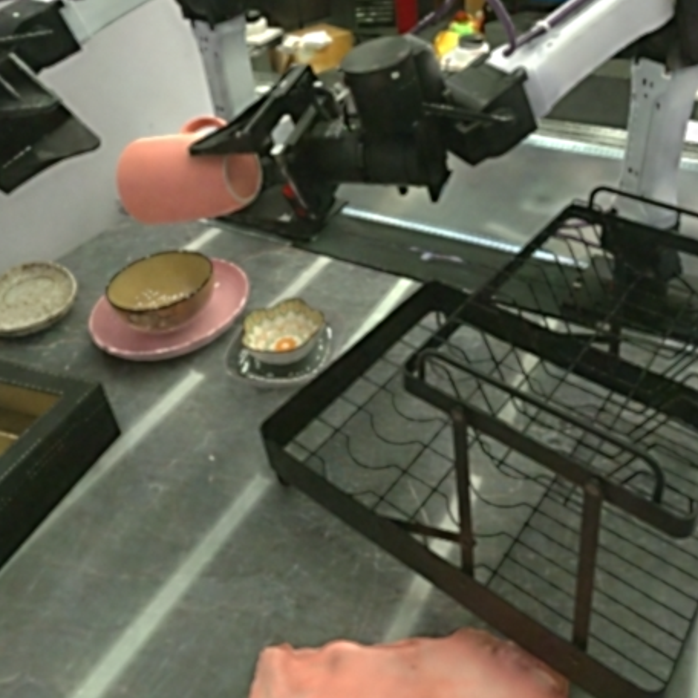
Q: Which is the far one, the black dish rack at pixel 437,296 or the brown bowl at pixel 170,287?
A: The brown bowl
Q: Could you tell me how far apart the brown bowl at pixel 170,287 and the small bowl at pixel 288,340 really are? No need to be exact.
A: About 8 inches
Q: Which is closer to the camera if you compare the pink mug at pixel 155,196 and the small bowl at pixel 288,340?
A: The pink mug
